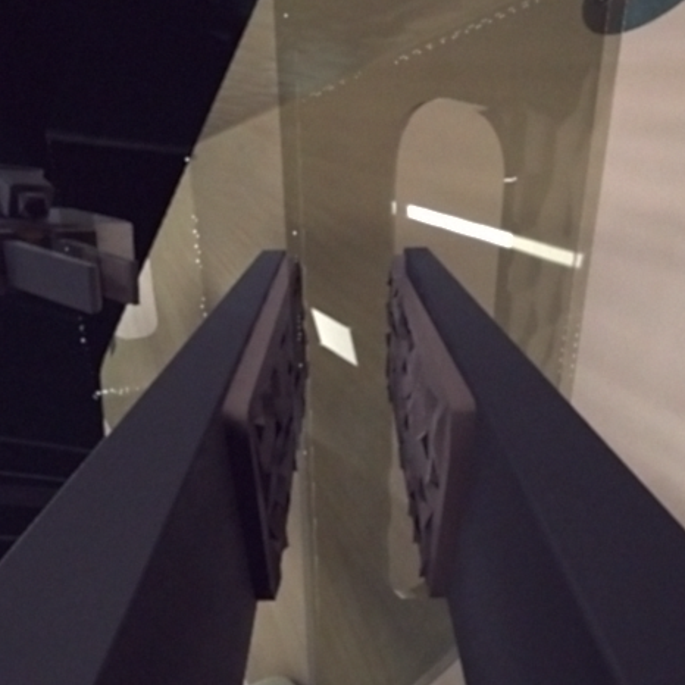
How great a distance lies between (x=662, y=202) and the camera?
5.49 inches

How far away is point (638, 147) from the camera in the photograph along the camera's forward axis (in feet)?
0.492

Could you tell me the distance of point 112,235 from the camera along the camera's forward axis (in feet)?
1.099

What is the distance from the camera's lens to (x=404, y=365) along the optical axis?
0.057 metres

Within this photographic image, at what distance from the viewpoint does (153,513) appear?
0.079ft

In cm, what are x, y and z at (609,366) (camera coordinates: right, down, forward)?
(8.4, 0.8, 13.7)

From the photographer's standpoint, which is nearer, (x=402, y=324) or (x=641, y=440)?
(x=402, y=324)

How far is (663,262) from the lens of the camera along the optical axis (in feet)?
0.440

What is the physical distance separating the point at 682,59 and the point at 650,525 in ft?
0.621

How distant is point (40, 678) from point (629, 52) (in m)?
0.222

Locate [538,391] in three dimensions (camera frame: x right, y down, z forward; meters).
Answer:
(0.015, 0.004, 0.034)

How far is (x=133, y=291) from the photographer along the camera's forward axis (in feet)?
0.852

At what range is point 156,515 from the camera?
0.079 feet

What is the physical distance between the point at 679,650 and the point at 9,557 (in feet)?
0.100

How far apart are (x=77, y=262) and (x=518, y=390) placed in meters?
0.260

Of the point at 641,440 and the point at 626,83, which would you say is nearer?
the point at 641,440

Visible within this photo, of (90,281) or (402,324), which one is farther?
(90,281)

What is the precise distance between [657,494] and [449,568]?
0.110m

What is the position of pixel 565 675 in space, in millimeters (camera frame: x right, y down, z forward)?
(11, 16, 20)

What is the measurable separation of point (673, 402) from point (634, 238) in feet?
0.179

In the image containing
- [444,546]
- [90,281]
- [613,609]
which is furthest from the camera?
[90,281]

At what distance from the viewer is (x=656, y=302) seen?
132mm

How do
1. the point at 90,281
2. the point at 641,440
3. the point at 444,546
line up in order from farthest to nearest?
the point at 90,281
the point at 641,440
the point at 444,546
